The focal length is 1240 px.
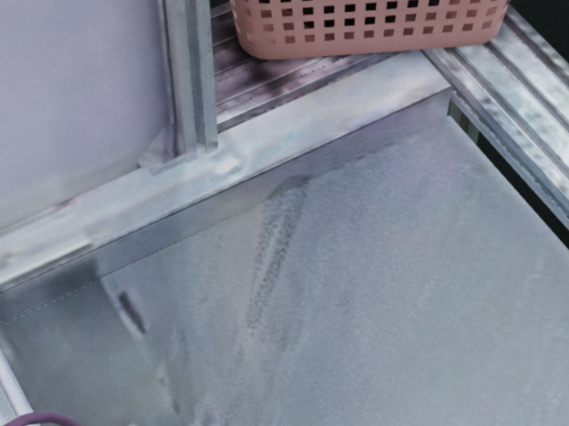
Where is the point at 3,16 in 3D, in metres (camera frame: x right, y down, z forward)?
(-0.184, -0.129, 0.810)

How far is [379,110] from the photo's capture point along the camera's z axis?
102.4cm

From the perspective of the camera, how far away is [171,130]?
97.6 centimetres

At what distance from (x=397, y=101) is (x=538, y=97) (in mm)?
116

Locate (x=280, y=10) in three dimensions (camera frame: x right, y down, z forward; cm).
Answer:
(-0.3, -16.2, 99.5)

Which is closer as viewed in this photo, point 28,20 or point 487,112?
point 28,20

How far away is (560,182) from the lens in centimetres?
97.0

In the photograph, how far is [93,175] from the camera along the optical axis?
3.208 feet

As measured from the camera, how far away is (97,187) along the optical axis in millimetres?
976

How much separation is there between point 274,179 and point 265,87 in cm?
8.9

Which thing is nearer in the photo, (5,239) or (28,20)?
(28,20)

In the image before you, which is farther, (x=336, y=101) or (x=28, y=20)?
(x=336, y=101)

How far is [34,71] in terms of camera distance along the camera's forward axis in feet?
2.823

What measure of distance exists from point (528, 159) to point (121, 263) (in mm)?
330

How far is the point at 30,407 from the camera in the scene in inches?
33.74

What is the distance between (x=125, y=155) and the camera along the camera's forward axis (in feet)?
3.218

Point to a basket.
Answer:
(457, 26)

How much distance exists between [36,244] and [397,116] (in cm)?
31.3
